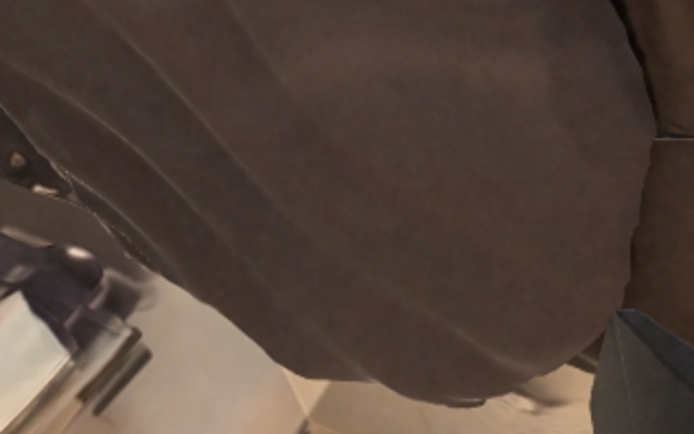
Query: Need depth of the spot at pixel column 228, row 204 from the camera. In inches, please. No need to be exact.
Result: around 15 inches
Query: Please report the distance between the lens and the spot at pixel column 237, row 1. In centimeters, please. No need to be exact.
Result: around 30 centimeters
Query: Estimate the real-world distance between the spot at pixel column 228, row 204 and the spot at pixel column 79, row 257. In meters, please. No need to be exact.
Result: around 1.40 meters
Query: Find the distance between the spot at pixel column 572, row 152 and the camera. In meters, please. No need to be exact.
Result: around 0.28 meters
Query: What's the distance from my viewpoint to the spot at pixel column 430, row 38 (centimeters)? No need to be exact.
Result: around 28 centimeters
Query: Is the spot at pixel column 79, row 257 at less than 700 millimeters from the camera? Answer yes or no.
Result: no
